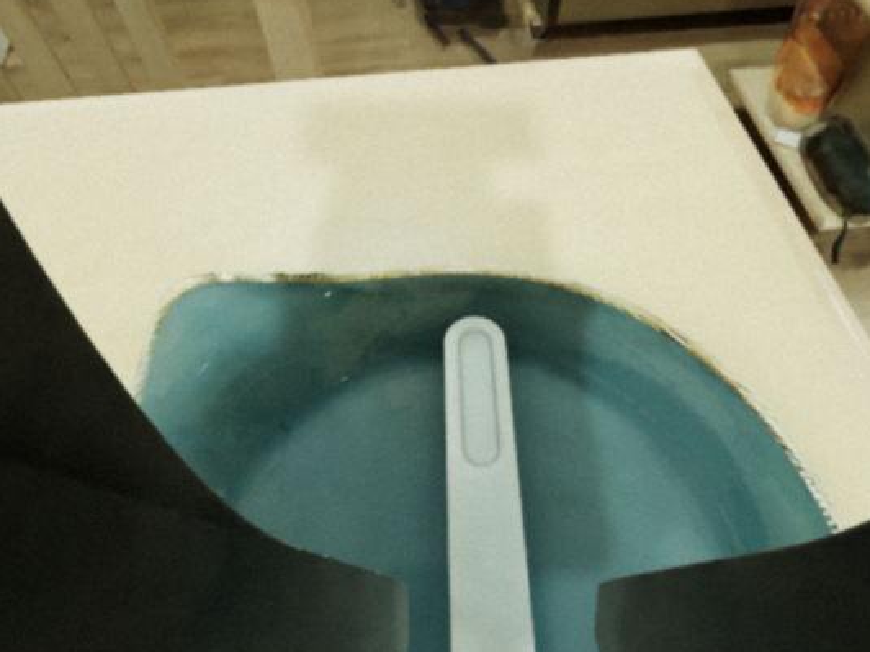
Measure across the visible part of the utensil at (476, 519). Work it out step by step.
True size ≈ 1.9 cm
Edge pixels: (448, 520), (523, 519)
Apparent size = √((523 − 448)² + (520 − 519)²) = 75 px
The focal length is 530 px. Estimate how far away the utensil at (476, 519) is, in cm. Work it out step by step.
Depth = focal length × true size / apparent size = 530 × 1.9 / 75 = 13.4 cm
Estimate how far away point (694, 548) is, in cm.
14.6
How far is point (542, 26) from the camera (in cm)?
150.0
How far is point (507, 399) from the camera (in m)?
0.150
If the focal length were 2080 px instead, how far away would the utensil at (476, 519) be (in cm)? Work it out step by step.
Depth = focal length × true size / apparent size = 2080 × 1.9 / 75 = 52.7 cm
